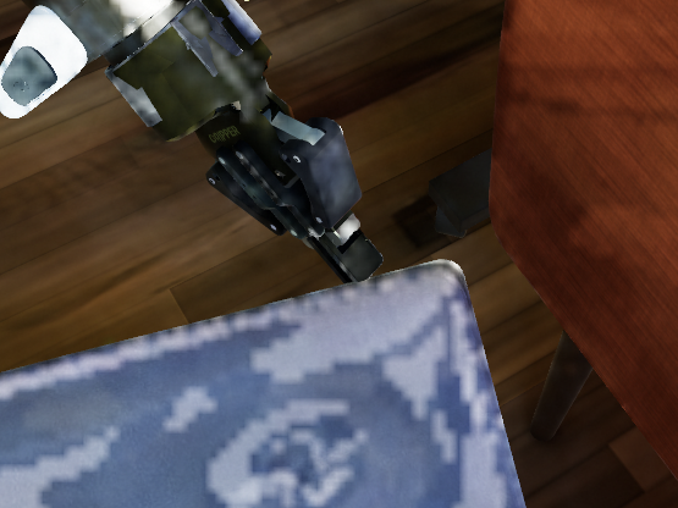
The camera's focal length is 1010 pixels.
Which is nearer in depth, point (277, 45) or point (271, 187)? Point (271, 187).
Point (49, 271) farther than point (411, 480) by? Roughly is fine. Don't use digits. Sixty-five centimetres.
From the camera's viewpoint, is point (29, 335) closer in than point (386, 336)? No.
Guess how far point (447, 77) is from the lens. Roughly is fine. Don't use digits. One hundred twenty-eight centimetres.
